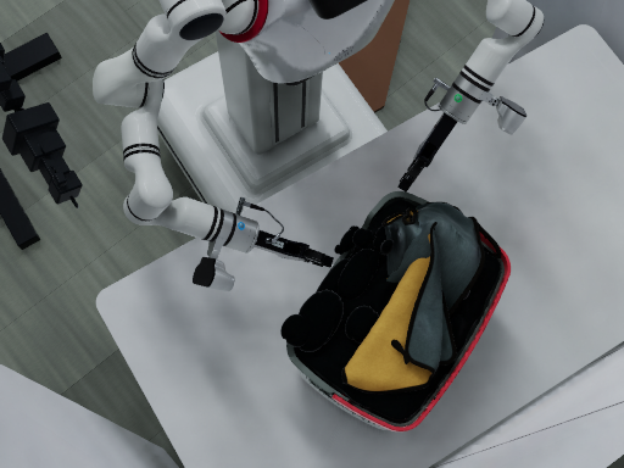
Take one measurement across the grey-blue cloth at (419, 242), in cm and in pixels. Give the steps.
True span: about 18.5 cm
Edge pixels: (382, 222), (478, 275)
Apparent span = sqrt((478 - 382)^2 + (275 - 222)^2) = 110 px
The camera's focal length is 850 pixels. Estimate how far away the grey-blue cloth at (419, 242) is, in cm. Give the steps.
Depth = focal length * true span / apparent span = 850 * 18.5 / 110 = 143.0 cm
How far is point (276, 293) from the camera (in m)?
1.645
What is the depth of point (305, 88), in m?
1.957
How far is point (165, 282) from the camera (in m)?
1.646
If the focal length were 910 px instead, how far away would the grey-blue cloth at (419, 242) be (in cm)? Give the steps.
Depth = focal length * true span / apparent span = 910 * 18.5 / 110 = 153.0 cm
